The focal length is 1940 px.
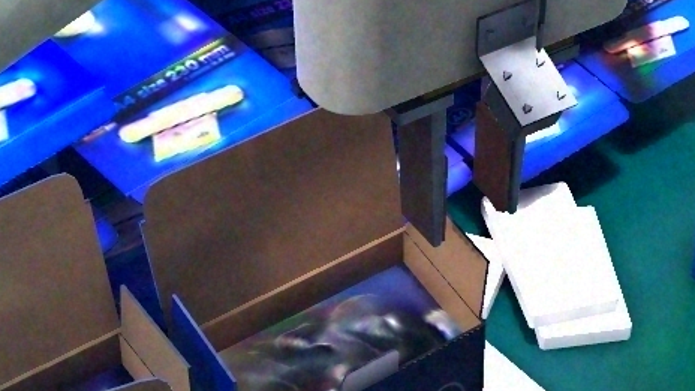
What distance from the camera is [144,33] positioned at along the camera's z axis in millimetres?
1150

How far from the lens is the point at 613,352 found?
1.327 metres

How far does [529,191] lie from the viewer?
54.92 inches

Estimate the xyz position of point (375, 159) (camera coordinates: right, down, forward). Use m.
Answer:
(0.013, -0.016, 0.879)

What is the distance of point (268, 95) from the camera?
1.114 metres

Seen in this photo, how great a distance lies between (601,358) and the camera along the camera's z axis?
132.3 centimetres

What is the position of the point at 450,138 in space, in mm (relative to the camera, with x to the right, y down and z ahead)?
(75, -42, 1424)

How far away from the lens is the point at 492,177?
2.773ft

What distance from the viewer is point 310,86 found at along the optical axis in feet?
2.463

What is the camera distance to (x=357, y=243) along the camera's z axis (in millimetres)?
901

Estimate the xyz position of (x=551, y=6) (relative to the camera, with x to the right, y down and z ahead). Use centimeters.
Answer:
(8.1, -7.5, 76.8)

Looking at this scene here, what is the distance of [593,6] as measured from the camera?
782 mm
